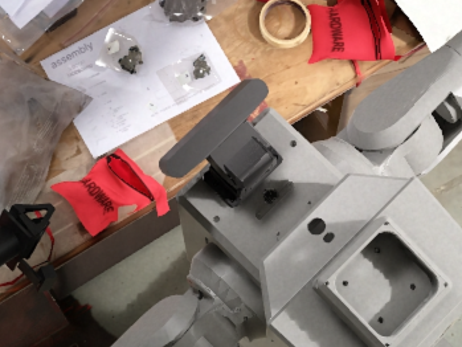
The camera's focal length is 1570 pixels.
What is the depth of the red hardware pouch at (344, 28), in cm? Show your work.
True span ≈ 14.5 cm
Edge pixels: (311, 29), (386, 27)
Apparent span = √((386 − 311)² + (29 − 27)²) = 75 px
Depth = focal length × true span ÷ apparent span = 1570 × 14.5 ÷ 75 = 303.5 cm
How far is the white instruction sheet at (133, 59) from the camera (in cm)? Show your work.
True span ≈ 21.1 cm
Edge pixels: (114, 22), (165, 120)
Apparent span = √((165 − 114)² + (120 − 22)²) = 110 px
Depth = focal length × true span ÷ apparent span = 1570 × 21.1 ÷ 110 = 301.2 cm
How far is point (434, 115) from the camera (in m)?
2.33
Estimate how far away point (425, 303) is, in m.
1.97
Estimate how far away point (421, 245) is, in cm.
202.8
